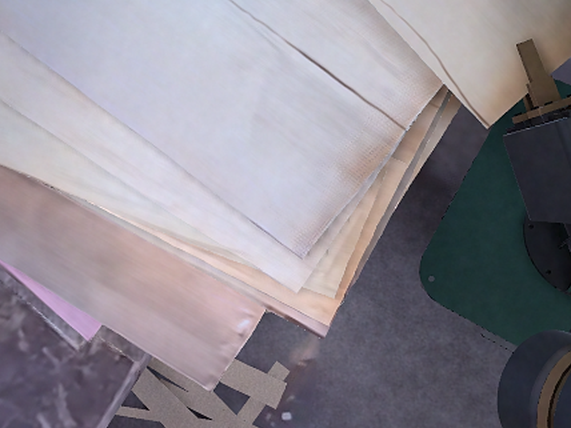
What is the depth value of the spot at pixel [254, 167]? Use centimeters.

Around 69.1 centimetres.

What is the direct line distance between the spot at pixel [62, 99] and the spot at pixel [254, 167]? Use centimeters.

Straight line: 23.2 centimetres.

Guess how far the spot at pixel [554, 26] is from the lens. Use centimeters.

Looks like 61.2 centimetres.

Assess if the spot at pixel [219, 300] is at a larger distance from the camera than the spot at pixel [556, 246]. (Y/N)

N

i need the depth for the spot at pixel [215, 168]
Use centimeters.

Depth: 69.6 centimetres.

